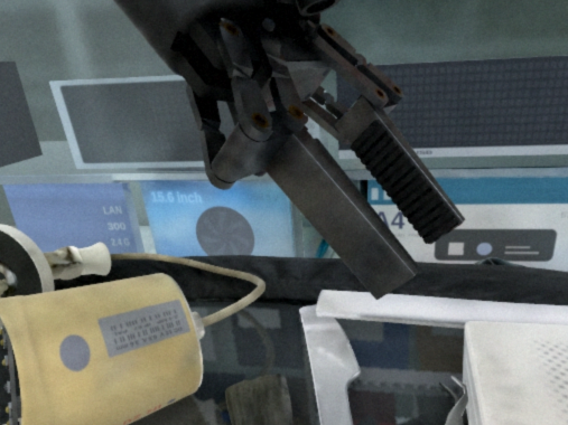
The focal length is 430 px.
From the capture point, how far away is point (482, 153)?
0.817 meters

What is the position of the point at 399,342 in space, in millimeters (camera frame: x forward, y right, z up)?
(225, 64, -72)

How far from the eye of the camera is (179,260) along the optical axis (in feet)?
1.058

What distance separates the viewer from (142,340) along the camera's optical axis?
17.2cm

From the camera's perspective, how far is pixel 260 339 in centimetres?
24.3

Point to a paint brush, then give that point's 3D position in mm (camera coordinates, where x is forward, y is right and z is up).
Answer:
(268, 399), at (176, -6, -79)

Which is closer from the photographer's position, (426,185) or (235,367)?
(426,185)

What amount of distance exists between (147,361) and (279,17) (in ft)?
0.508

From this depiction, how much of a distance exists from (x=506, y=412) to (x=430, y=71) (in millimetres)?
764

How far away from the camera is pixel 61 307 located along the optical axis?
170mm

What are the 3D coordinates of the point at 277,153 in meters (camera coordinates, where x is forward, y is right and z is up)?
(0.163, -0.002, 0.022)

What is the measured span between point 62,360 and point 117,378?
20 millimetres

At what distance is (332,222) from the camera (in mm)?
160

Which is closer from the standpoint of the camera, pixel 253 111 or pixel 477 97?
pixel 253 111

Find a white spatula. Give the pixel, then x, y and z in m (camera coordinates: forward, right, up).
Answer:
(336, 352), at (0.218, 0.028, -0.074)

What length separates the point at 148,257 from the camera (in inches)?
13.00

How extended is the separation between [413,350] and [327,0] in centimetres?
17.1

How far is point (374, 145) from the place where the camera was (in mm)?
206

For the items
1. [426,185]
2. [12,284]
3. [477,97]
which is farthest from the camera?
[477,97]
